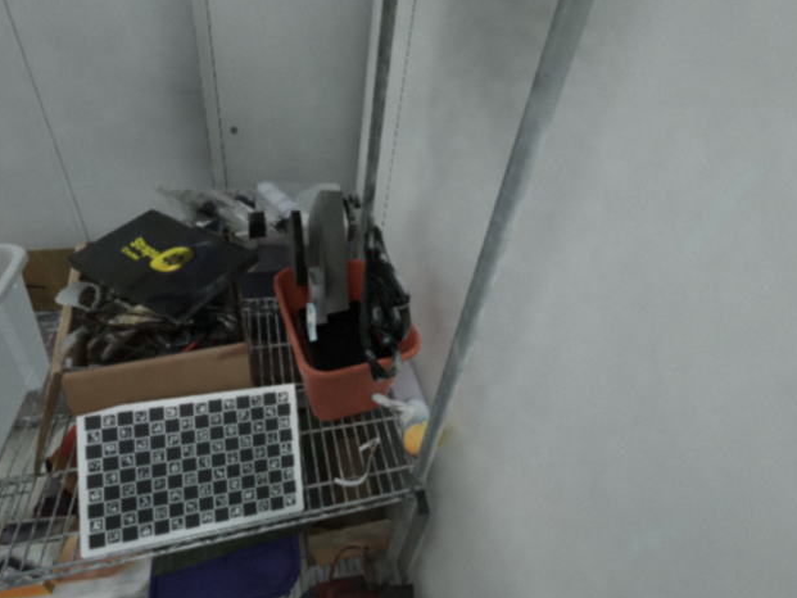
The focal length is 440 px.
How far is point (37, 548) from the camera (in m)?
0.90
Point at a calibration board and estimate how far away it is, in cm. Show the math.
Position in the image: (252, 448)
Endpoints: (178, 398), (196, 533)
Size in pixels = √((196 - 178)² + (533 - 398)²) = 136 px
Actual size ≈ 19.9 cm
Depth = focal length · actual size / size in pixels = 440 · 19.9 / 136 = 64.4 cm
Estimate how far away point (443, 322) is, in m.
0.81
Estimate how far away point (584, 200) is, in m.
0.43
